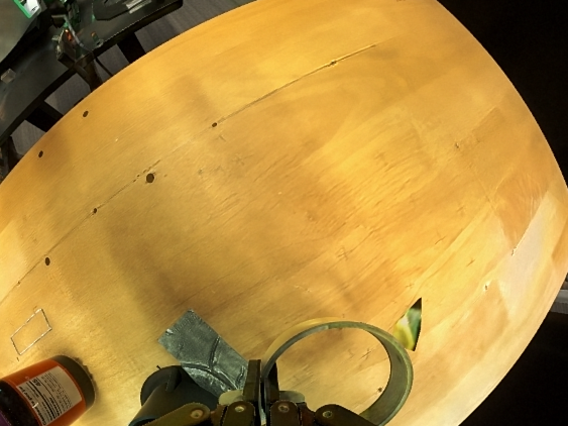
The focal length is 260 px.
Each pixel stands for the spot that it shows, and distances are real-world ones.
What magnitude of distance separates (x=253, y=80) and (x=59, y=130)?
24.2cm

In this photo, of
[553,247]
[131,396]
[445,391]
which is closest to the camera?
[131,396]

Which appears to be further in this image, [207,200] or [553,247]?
[553,247]

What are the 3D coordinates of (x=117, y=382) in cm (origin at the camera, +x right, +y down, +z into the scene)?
(-16.4, 17.3, 18.7)

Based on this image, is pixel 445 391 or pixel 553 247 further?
pixel 553 247

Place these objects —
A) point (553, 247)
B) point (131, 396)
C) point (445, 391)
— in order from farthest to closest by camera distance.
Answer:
point (553, 247) → point (445, 391) → point (131, 396)

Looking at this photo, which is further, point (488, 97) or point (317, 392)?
point (488, 97)

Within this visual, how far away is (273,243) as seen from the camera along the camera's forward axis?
0.715 ft

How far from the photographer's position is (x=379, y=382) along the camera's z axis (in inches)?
8.08

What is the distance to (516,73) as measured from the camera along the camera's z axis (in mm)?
276

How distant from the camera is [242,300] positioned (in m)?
0.210

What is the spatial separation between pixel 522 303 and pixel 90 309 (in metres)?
0.502

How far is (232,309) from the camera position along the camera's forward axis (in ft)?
0.682

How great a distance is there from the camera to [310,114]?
23.7cm

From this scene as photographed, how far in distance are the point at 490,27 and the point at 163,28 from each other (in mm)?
1661

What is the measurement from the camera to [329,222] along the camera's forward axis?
22.4cm

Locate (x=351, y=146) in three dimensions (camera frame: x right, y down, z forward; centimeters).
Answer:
(6.4, -6.2, 23.5)

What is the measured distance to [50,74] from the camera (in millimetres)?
248

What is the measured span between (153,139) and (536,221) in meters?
0.484

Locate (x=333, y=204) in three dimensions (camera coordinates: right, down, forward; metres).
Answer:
(0.043, -0.007, 0.226)

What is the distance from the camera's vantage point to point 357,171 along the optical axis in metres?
0.232

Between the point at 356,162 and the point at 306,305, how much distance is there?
0.136 metres

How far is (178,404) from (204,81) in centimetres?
29.4
